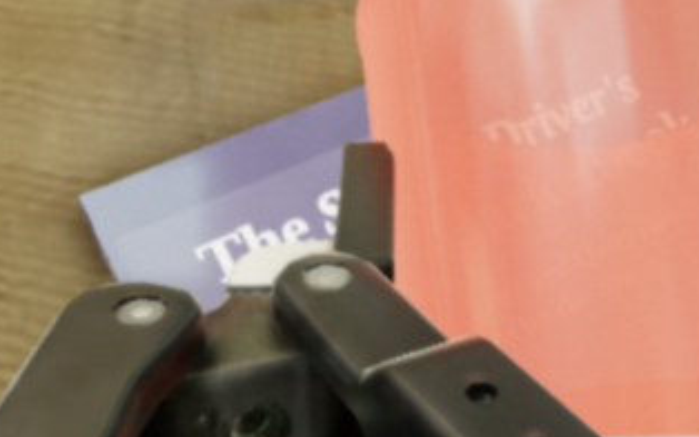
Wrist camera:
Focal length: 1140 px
distance camera to the surface at (339, 61) ... 30.7 centimetres
distance camera to the surface at (319, 192) ... 27.8 centimetres
distance camera to the surface at (203, 154) ... 28.1 centimetres
distance camera to the surface at (18, 175) ... 28.2 centimetres
distance camera to the surface at (441, 355) ... 10.1 centimetres
distance camera to the surface at (379, 311) ... 11.5 centimetres
